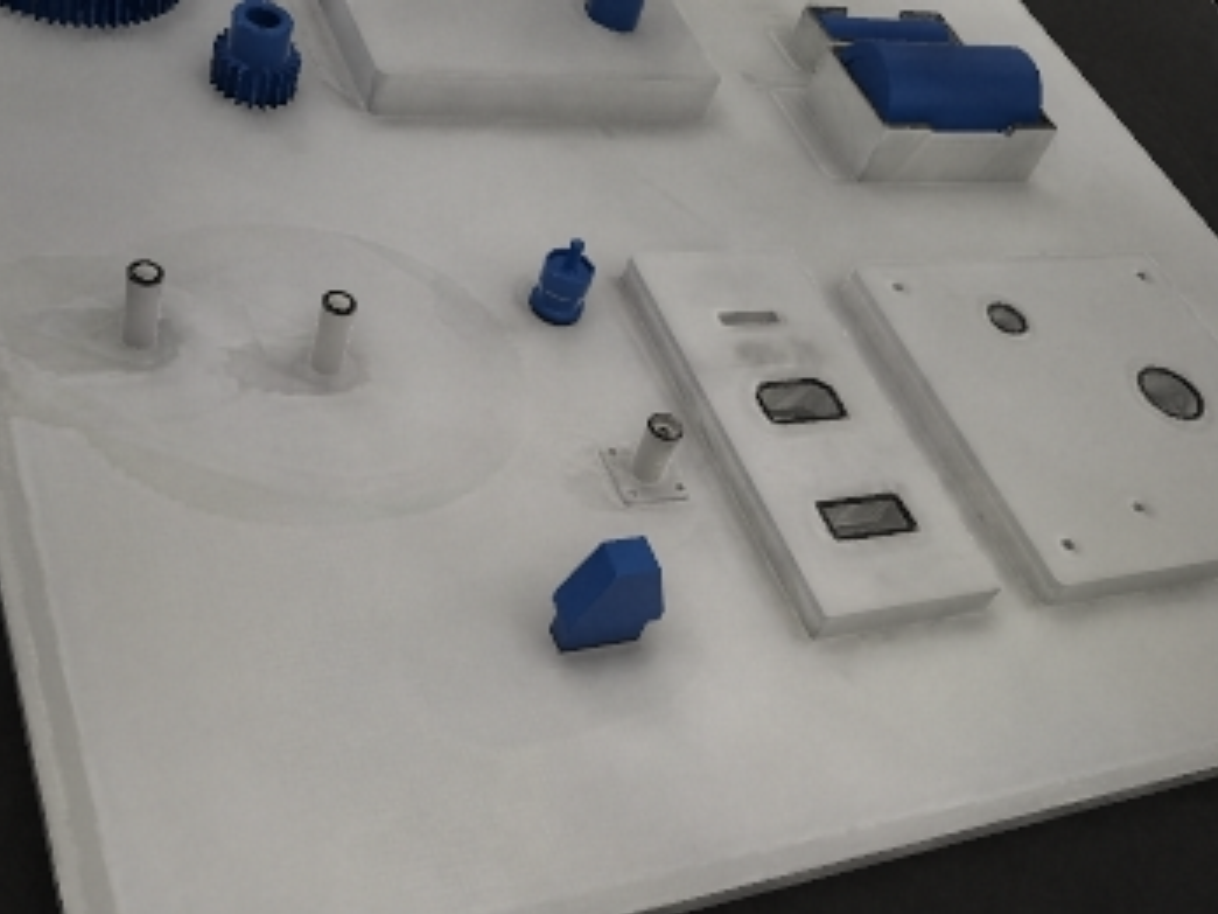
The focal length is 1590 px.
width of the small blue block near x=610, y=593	0.02m
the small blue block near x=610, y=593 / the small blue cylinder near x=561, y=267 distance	0.11m
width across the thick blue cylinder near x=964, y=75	0.03m
